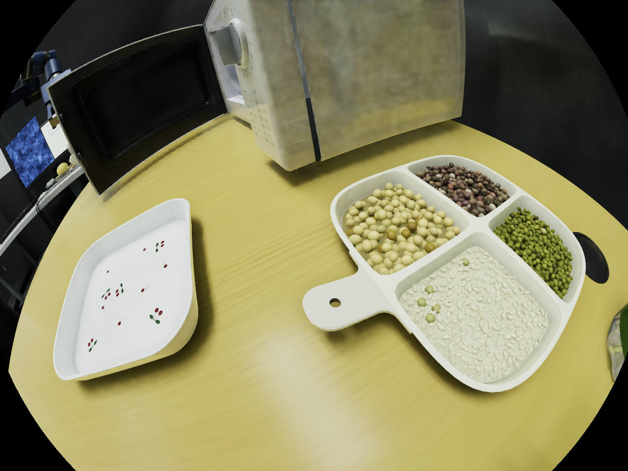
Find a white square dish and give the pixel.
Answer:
(128, 300)

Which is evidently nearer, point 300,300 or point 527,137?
point 300,300

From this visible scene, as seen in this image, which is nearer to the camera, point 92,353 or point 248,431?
point 248,431

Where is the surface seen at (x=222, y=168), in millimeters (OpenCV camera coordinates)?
(-116, -84, 267)

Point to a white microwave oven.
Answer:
(275, 58)

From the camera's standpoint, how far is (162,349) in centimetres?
8.5

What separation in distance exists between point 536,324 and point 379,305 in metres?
0.092

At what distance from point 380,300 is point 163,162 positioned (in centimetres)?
43.2

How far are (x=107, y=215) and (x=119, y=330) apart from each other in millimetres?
248

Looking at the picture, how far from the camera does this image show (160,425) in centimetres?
7.3

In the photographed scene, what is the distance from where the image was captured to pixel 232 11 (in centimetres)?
11.3

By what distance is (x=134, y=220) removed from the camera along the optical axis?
0.177m

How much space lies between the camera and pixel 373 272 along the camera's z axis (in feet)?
0.351

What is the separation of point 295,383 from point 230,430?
4.1cm

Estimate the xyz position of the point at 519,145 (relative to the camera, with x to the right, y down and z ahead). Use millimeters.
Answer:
(449, -197, 334)

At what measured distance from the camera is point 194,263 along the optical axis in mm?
156

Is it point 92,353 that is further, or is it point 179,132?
point 179,132

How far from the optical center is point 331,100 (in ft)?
0.553

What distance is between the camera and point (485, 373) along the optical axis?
68 millimetres
